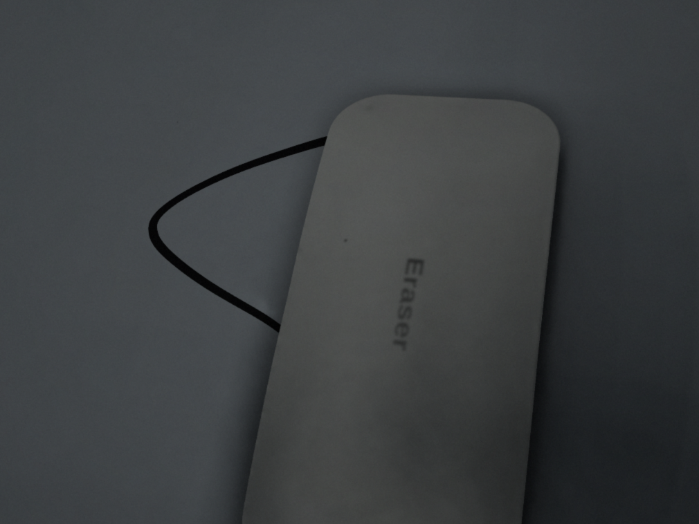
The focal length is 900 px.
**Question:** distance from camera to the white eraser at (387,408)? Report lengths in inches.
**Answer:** 8 inches

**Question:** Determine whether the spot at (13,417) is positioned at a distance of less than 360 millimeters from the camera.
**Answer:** yes

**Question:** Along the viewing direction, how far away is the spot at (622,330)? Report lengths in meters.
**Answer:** 0.23 meters

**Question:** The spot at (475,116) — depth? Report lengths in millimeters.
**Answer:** 234 millimeters

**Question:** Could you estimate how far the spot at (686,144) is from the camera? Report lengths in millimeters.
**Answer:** 246 millimeters

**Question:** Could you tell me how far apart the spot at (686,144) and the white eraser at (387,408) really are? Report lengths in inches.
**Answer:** 5 inches

